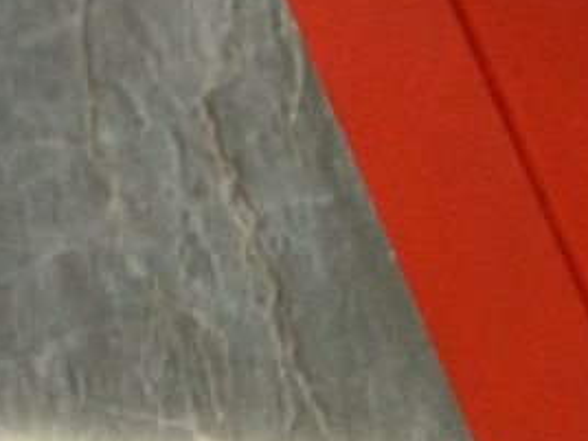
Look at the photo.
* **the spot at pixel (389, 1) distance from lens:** 209 millimetres
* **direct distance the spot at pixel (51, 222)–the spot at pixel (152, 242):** 17 millimetres
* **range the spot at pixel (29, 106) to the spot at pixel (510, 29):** 76 millimetres
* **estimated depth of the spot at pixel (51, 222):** 230 millimetres
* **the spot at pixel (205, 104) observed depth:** 221 millimetres
